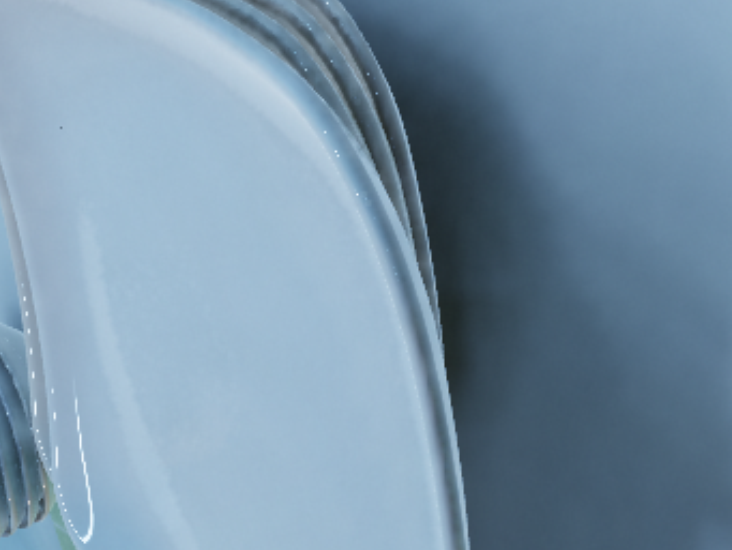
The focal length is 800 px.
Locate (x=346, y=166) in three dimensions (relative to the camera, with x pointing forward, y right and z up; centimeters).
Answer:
(10.9, -0.2, 1.5)

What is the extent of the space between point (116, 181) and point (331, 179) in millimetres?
127

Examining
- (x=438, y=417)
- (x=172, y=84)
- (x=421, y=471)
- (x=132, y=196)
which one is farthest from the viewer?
(x=132, y=196)

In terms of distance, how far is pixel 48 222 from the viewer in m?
0.303

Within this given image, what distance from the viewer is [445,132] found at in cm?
19.1

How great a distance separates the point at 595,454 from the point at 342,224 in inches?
3.32

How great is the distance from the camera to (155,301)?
252 millimetres

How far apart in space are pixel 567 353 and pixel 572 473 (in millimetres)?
32

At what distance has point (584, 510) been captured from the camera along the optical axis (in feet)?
0.631

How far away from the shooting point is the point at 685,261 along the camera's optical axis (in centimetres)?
15.2

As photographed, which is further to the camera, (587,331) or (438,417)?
(587,331)

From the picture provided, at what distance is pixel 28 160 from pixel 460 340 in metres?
0.173

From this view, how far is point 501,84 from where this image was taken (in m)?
0.174

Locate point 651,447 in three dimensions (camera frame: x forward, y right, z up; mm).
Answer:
(171, 62, -38)

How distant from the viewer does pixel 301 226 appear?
16.7 cm

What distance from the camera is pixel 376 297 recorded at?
14.8 cm

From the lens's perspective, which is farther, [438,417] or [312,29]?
[312,29]
